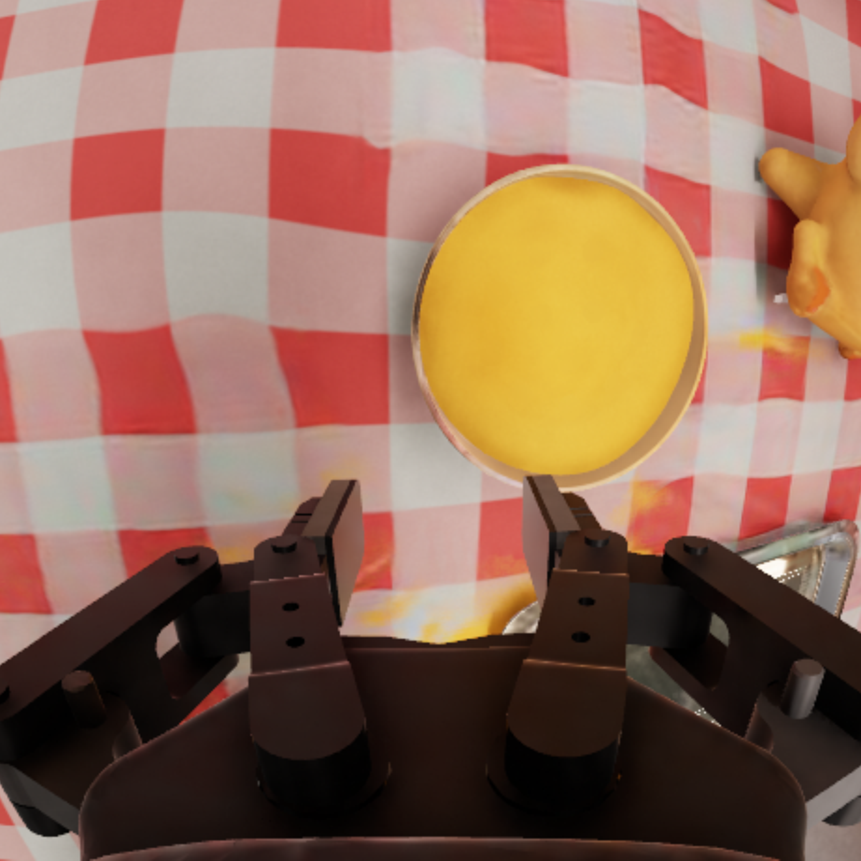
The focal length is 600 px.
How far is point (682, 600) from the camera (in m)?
0.10
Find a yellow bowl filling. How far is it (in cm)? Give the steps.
Pixel: (527, 443)
Edge pixels: (488, 455), (621, 190)
Size in the image = √((621 − 488)² + (455 − 190)²) = 297 px
Physical size ≈ 10.9 cm
Depth = focal length × physical size ÷ size in the image = 600 × 10.9 ÷ 297 = 22.0 cm
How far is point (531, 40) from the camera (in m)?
0.23
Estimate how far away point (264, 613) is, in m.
0.08
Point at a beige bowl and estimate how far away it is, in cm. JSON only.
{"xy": [673, 413], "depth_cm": 22.4}
